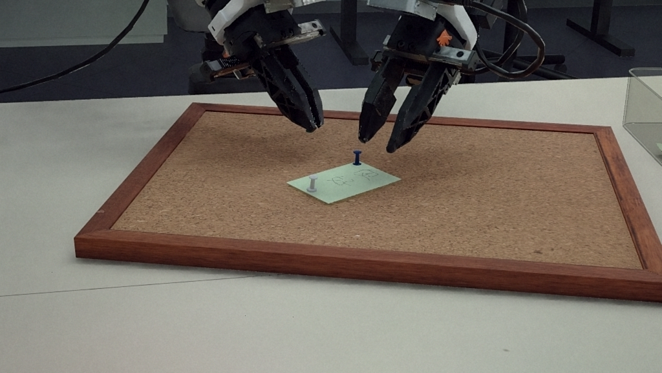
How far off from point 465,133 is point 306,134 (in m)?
0.144

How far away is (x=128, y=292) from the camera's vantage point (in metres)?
0.591

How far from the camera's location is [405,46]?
27.79 inches

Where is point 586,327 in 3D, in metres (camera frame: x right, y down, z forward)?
(0.155, 0.086, 0.558)

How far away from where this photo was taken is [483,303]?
0.584 m

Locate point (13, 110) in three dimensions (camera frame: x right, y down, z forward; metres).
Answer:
(-0.317, -0.076, 0.918)

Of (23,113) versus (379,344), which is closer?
(379,344)

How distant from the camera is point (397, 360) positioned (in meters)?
0.524

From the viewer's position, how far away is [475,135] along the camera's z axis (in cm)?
82.9

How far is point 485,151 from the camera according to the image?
793mm

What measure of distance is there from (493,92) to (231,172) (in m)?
0.370

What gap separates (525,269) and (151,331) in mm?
239

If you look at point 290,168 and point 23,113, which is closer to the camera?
point 290,168

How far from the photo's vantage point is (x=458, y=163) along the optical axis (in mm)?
766

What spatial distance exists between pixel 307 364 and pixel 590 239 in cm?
23.8

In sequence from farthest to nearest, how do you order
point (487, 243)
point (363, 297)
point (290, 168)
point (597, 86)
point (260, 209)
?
point (597, 86)
point (290, 168)
point (260, 209)
point (487, 243)
point (363, 297)

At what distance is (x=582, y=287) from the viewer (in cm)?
58.9
